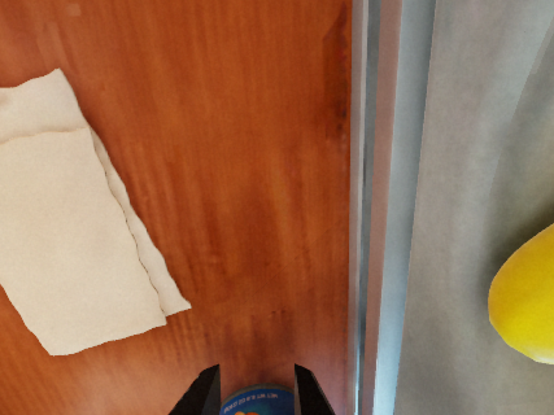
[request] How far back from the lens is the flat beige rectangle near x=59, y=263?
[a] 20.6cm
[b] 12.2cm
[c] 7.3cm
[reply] [b] 12.2cm
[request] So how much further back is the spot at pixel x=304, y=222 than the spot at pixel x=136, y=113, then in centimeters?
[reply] 2.3cm.
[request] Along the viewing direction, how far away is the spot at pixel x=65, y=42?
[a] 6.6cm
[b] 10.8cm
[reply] [b] 10.8cm
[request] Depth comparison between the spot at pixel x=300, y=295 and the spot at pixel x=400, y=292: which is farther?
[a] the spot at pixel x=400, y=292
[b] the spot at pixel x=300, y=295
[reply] [b] the spot at pixel x=300, y=295
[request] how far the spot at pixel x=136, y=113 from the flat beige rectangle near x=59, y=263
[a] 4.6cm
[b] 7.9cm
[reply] [b] 7.9cm
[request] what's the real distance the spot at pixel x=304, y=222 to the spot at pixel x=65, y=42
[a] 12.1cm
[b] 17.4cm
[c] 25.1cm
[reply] [a] 12.1cm
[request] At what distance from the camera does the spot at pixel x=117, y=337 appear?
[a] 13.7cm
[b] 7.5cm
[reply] [a] 13.7cm
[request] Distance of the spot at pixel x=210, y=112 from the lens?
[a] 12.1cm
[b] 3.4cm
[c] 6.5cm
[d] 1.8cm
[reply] [a] 12.1cm
